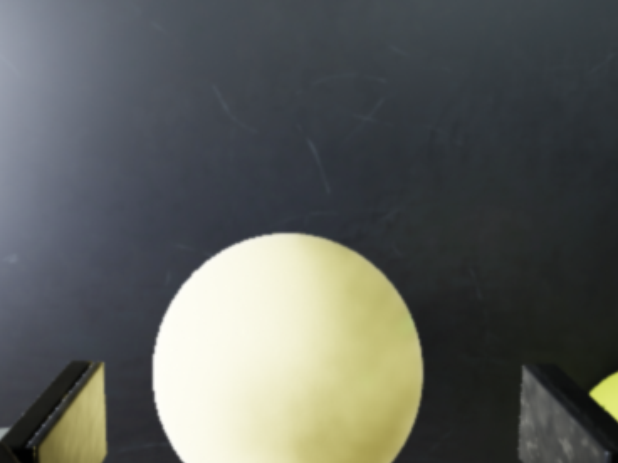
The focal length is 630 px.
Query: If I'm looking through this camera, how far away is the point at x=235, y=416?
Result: 144 millimetres.
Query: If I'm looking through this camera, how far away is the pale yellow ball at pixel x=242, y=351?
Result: 145 millimetres.
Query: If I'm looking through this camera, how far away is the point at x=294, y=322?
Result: 146 millimetres.
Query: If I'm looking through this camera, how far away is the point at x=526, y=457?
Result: 131 millimetres.
